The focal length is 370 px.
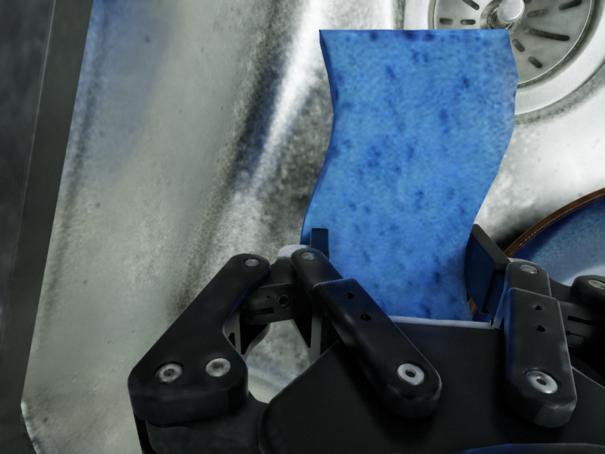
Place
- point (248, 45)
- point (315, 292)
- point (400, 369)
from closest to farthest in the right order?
point (400, 369) < point (315, 292) < point (248, 45)

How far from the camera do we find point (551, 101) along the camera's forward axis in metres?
0.206

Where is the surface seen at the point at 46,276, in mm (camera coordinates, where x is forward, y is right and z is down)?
(129, -89, 17)

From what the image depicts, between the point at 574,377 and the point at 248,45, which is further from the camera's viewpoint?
the point at 248,45

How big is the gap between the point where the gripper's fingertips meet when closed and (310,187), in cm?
7.3

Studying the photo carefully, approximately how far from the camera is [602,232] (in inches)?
7.66

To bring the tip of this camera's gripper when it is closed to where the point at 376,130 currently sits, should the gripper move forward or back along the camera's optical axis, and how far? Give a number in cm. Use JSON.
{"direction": "back", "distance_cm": 3.0}

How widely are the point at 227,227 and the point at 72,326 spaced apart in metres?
0.104

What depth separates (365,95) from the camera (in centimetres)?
13.9

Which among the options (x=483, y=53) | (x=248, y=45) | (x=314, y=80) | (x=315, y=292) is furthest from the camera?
(x=314, y=80)

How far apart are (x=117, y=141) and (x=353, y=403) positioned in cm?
11.7

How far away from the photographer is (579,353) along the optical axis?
0.385 feet

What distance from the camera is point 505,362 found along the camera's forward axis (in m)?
0.080

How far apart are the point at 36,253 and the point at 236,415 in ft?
0.279

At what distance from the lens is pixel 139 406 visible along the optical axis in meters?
0.074

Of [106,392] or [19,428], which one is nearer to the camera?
[19,428]

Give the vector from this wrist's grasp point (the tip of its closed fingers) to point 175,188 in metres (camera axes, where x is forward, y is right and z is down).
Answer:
(0.008, -0.102, -0.022)

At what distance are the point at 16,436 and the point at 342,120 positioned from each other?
16.9cm

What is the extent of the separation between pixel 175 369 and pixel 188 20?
126 millimetres

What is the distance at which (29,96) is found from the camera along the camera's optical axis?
0.097 m

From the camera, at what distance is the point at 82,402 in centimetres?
16.2

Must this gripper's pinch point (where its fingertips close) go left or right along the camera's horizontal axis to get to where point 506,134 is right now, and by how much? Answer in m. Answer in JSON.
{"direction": "right", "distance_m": 0.036}

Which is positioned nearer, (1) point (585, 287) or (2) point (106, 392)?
(1) point (585, 287)

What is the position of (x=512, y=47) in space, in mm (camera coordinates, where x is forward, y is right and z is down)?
(219, 124, -106)

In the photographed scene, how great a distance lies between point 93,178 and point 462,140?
13.6 centimetres

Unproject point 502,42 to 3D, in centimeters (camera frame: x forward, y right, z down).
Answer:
(13.2, 7.2, -6.6)

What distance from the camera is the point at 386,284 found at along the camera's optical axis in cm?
15.4
